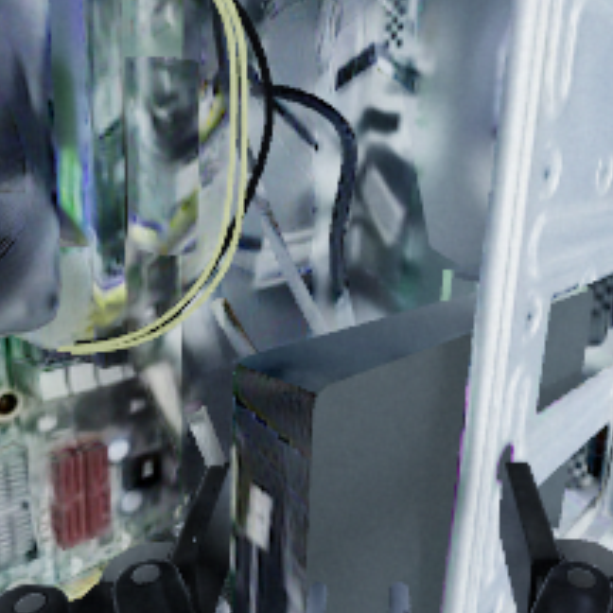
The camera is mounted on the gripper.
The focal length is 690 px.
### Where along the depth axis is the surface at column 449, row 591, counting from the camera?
Around 17.8 cm

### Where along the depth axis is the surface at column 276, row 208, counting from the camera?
Around 30.2 cm

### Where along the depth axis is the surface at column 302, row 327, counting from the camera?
Around 33.1 cm

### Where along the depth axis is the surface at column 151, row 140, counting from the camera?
Around 22.0 cm

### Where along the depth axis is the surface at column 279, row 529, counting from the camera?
Around 15.1 cm

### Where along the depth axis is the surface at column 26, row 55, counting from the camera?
Around 13.8 cm

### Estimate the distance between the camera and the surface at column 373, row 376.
Around 15.0 cm

